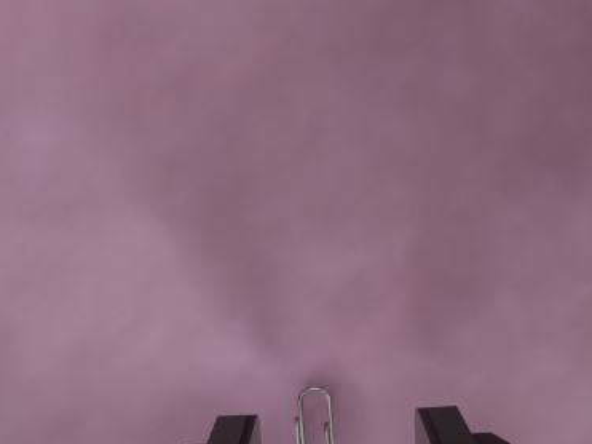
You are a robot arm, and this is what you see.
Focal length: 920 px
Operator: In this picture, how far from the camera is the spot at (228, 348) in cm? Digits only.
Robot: 18.5
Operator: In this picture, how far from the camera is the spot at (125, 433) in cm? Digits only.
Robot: 18.8
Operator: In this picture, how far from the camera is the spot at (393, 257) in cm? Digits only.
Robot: 18.2
